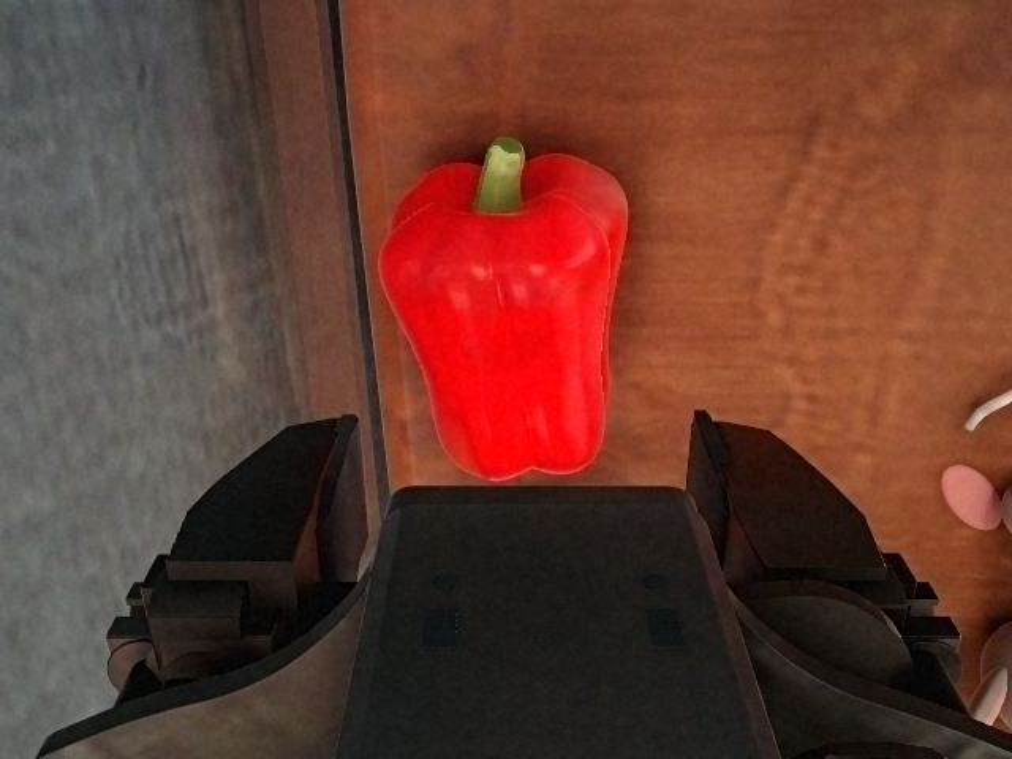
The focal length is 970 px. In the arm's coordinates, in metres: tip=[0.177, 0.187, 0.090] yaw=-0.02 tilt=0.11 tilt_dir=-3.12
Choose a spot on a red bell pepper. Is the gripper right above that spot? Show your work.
Red bell pepper: pixel (549, 252)
Spot straight below the gripper: (538, 383)
Gap right in the image ~ 0.001 m
Gap up in the image ~ 0.027 m
Image right, in the arm's axes = (cos(yaw), sin(yaw)) = (cos(-0.02), sin(-0.02)) = (1.000, -0.020)
Image up, in the arm's axes = (-sin(yaw), cos(yaw)) = (0.020, 1.000)
Move = gap right * image right + gap up * image up = 0.001 * (1.000, -0.020) + 0.027 * (0.020, 1.000) = (0.002, 0.027) m
Goal = tip + move = (0.177, 0.187) + (0.002, 0.027) = (0.179, 0.214) m
Length of the move = sqrt(0.002**2 + 0.027**2) = 0.027 m
Lined up (within 0.02 m)? 0.027 >= 0.02, so no
